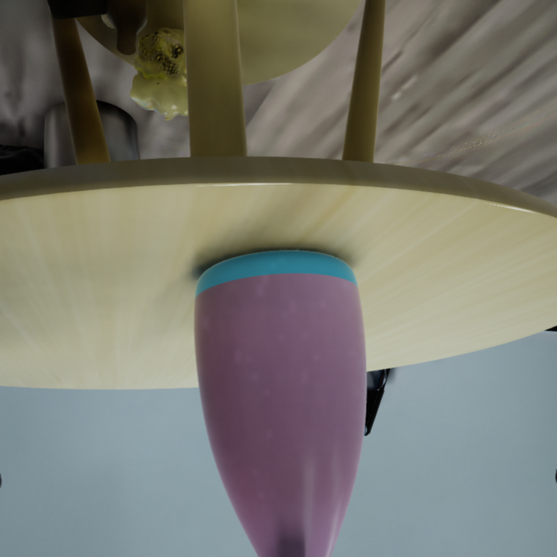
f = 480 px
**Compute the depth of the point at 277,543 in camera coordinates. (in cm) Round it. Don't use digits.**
nineteen centimetres

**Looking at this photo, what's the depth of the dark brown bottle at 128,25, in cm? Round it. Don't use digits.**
fifty-two centimetres

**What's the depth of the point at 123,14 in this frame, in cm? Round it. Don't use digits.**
fifty-one centimetres

